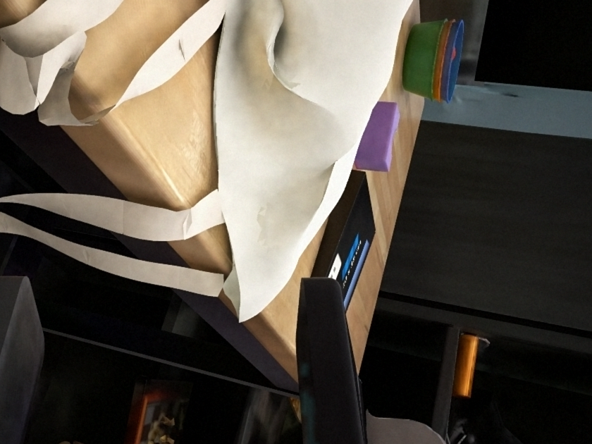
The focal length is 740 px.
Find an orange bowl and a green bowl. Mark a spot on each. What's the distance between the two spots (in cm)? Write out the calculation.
Orange bowl: pixel (442, 39), depth ~ 104.6 cm
Green bowl: pixel (426, 51), depth ~ 105.1 cm
Offset across the image ~ 2.6 cm
Depth offset = 105.1 - 104.6 = 0.5 cm
Distance = sqrt(offset across the image**2 + depth offset**2) = sqrt(2.6**2 + 0.5**2) = 2.6 cm
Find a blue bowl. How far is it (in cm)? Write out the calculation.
Location: (449, 67)
Edge pixels: (445, 100), (458, 21)
Apparent span = sqrt((458 - 445)**2 + (100 - 21)**2) = 80 px
Actual span ~ 11.3 cm
Distance = focal length * actual span / apparent span = 740 * 11.3 / 80 = 104.5 cm
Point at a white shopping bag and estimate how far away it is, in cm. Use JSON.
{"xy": [280, 98], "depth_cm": 45.2}
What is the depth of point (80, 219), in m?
0.463
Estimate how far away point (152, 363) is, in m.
1.616
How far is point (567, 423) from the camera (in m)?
1.756
